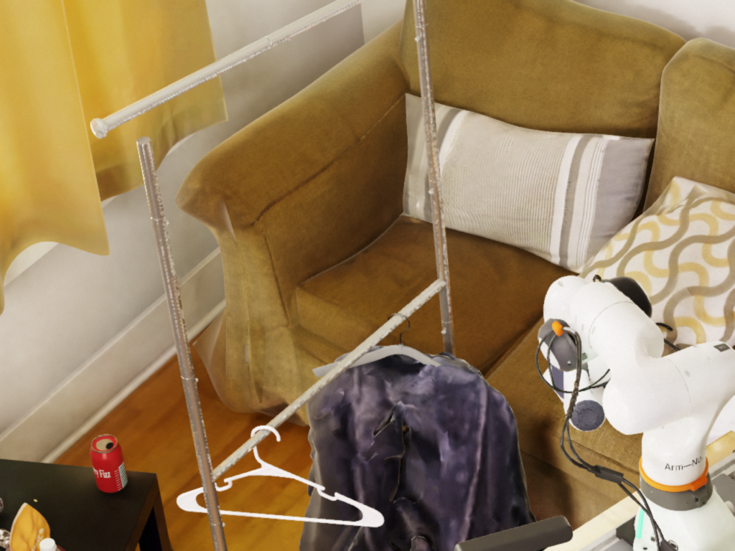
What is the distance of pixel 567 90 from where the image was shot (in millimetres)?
5182

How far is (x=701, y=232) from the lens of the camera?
4805 millimetres

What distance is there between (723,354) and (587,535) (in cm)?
49.4

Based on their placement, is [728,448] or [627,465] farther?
[627,465]

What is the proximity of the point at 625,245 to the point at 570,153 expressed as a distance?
29.7 cm

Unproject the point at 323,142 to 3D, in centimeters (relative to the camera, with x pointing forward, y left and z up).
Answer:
(519.2, 10.2, 30.8)

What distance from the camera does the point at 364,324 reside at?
16.663 feet

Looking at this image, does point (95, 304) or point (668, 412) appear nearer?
point (668, 412)

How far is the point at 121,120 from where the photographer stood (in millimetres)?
3638

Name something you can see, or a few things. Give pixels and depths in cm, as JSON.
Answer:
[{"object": "metal clothes rack", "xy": [204, 454], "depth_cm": 405.8}, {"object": "white hanger", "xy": [373, 515], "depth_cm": 427.2}, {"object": "red soda can", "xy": [108, 474], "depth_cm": 465.8}, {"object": "grey hanger", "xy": [382, 353], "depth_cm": 450.0}]

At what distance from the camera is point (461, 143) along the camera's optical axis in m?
5.230

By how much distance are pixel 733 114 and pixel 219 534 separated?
1.557 m

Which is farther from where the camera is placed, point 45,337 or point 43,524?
point 45,337

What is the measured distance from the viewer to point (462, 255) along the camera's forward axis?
520.9 centimetres

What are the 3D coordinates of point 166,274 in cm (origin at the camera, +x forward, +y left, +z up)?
(380.5, 34.1, 0.2)

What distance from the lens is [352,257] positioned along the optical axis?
5.261 metres

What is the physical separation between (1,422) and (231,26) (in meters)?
1.109

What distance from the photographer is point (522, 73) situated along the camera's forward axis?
522.2 centimetres
